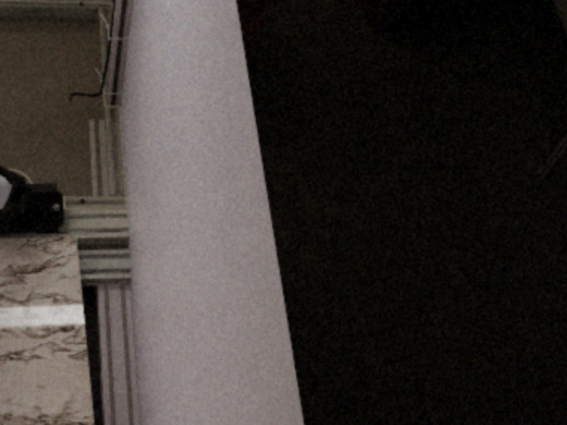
Less than 300cm from the camera: is that where the point at (44, 410) is? True or false?
Answer: True
The point at (466, 347) closer than 200cm to the lens? True or false?
Answer: False
What's the front-to-back distance from the point at (130, 334) to the point at (322, 352), relative to the camera?
Answer: 86cm
i need the depth for the point at (407, 177)
Answer: 297cm
What's the camera's distance to the point at (276, 196)?
Answer: 284cm
